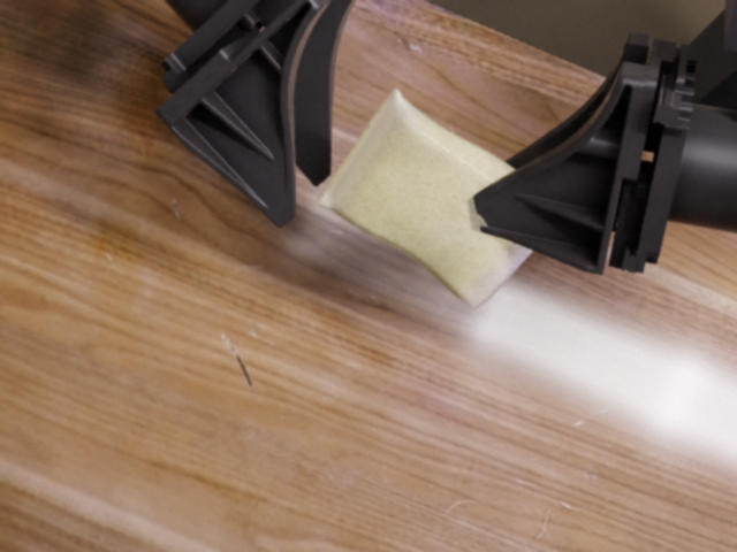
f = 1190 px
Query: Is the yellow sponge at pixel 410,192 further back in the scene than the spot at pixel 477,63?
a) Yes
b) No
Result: b)
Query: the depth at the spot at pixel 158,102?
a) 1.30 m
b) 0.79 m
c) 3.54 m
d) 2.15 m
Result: b)
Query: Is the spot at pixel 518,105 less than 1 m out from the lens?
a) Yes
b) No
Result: a)
